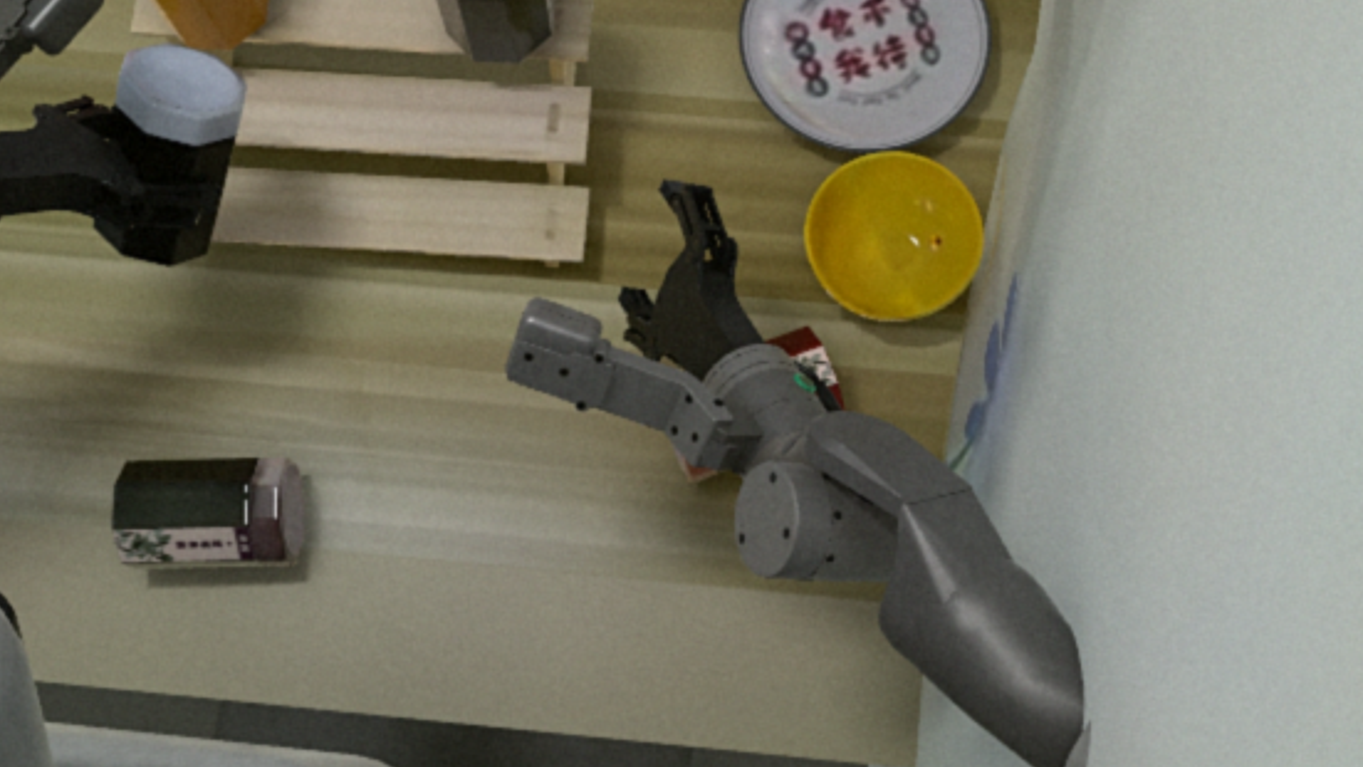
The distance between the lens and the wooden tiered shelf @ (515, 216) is 43 in.
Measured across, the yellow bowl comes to 5 in.
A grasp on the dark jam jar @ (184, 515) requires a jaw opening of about 4 in.
